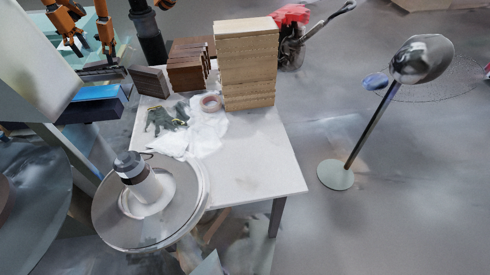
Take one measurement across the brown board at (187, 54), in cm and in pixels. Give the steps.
Physical size ≈ 18.2 cm
Opposite edges: (170, 54), (203, 54)
Size in pixels = 203 - 170 = 33 px
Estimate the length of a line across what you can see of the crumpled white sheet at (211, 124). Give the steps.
Physical size ≈ 17.0 cm
Opposite edges: (193, 127), (229, 123)
Size in pixels = sqrt((229 - 193)^2 + (127 - 123)^2) = 36 px
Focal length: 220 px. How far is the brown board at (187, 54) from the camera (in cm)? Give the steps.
Depth = focal length * physical size / size in pixels = 220 * 18.2 / 33 = 121.3 cm
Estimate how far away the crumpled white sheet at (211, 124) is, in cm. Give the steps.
Depth = focal length * physical size / size in pixels = 220 * 17.0 / 36 = 103.9 cm
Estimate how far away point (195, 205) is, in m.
0.766
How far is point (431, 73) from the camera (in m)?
1.018
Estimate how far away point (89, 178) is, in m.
1.165
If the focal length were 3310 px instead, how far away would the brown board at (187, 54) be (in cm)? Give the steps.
Depth = focal length * physical size / size in pixels = 3310 * 18.2 / 33 = 1825.5 cm
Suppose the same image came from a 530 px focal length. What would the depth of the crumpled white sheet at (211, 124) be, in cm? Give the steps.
Depth = focal length * physical size / size in pixels = 530 * 17.0 / 36 = 250.3 cm
